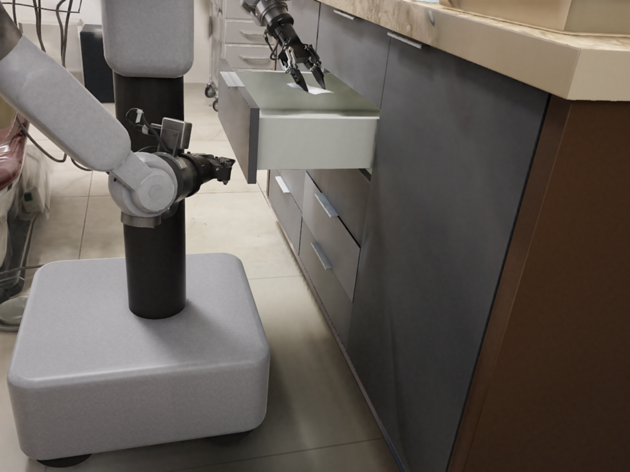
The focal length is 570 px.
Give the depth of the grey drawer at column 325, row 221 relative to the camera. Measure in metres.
1.56 meters.

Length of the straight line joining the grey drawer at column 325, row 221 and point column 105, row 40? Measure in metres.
0.76 meters.

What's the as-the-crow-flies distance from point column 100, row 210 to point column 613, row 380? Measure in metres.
1.98 meters.

